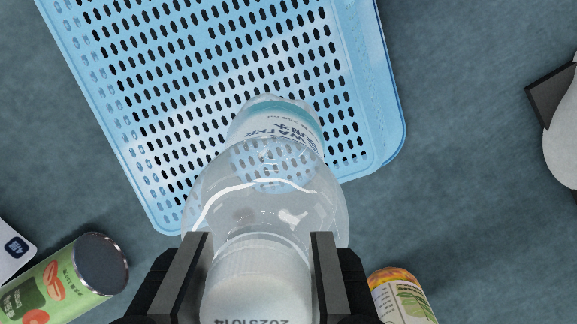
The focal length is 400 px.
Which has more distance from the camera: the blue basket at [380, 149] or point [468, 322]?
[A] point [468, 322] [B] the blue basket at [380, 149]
[A] point [468, 322]
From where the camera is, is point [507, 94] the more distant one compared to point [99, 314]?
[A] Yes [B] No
[B] No
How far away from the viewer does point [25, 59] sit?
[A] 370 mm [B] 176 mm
[A] 370 mm
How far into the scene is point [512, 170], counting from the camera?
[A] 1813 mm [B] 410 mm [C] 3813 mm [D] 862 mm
[B] 410 mm
